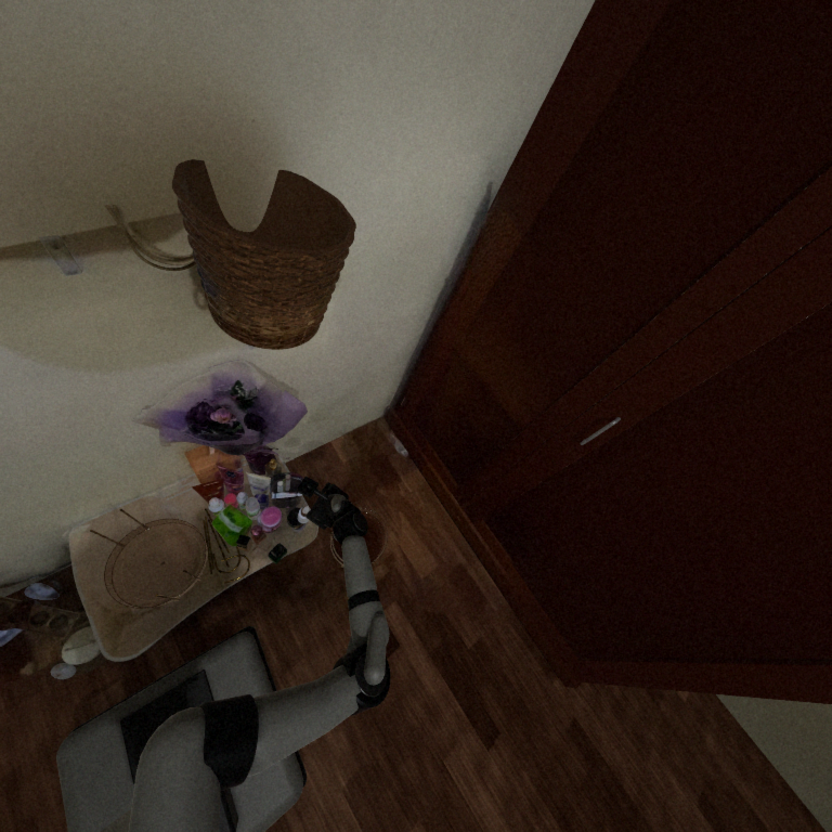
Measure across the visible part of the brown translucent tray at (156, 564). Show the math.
Actual span ≈ 23.9 cm
Opposite edges: (144, 524), (166, 603)
Span in the image = √((166 − 144)² + (603 − 524)²) = 82 px
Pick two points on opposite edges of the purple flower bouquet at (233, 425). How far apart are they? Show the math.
Actual span ≈ 33.5 cm
Opposite edges: (178, 385), (275, 455)
Span in the image = √((275 − 178)² + (455 − 385)²) = 120 px
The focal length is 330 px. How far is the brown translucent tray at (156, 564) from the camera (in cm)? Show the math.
Depth = focal length × actual span ÷ span in the image = 330 × 23.9 ÷ 82 = 96.2 cm
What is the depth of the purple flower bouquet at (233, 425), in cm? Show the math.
Depth = focal length × actual span ÷ span in the image = 330 × 33.5 ÷ 120 = 92.1 cm
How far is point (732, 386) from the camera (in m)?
0.708
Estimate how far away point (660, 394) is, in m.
0.803
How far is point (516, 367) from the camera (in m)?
1.106
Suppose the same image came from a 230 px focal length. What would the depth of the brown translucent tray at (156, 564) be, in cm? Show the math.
Depth = focal length × actual span ÷ span in the image = 230 × 23.9 ÷ 82 = 67.0 cm
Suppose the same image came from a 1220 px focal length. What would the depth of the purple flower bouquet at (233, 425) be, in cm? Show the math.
Depth = focal length × actual span ÷ span in the image = 1220 × 33.5 ÷ 120 = 340.6 cm
